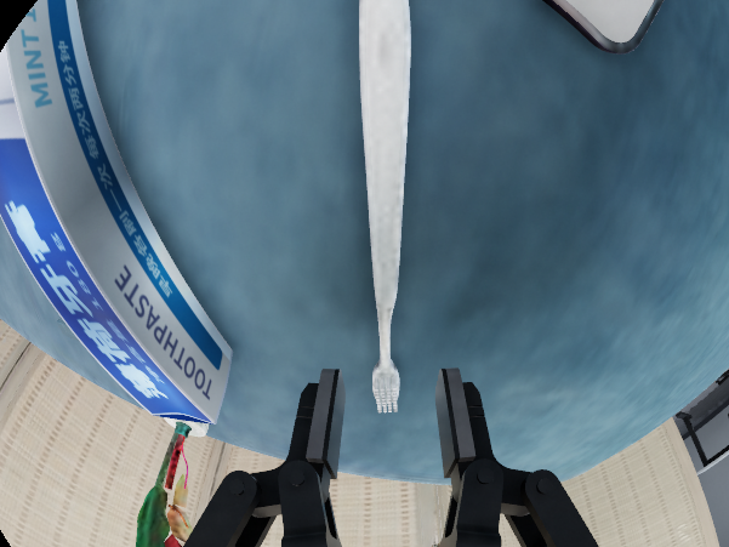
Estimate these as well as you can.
State the distance between the gripper fingertips and the white toothbrush located at (377, 107).
9.8 centimeters
How far does the hand have to reach forward to get level with point (381, 49)?
3.0 centimeters
is it lined up with point (393, 60) within 5 centimeters or not
Return a boolean.
false
Give the along-axis distance from the fingertip plane to point (393, 60).
3.0 centimeters
Depth reading at point (609, 20)?
5.4 centimeters
how much do we shift the wrist sideways to center the fingers on point (609, 20)
6.9 centimeters right
How much lateral travel brings the tool tip in line with point (381, 49)?
0.3 centimeters left
